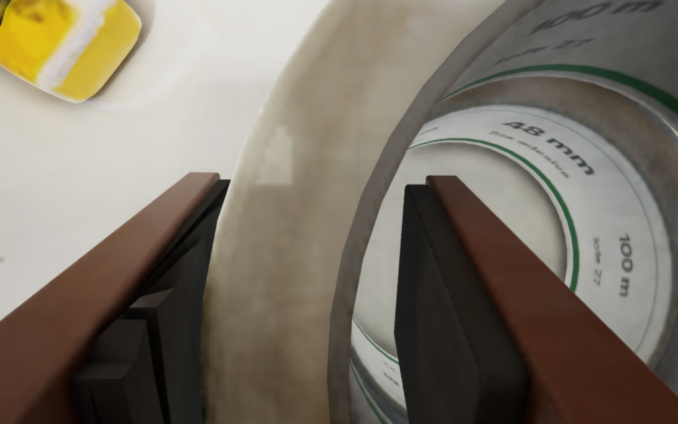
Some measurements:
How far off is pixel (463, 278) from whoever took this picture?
0.037 meters.
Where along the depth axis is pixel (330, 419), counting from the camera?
0.039 meters.
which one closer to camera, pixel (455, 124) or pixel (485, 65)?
Pixel (485, 65).
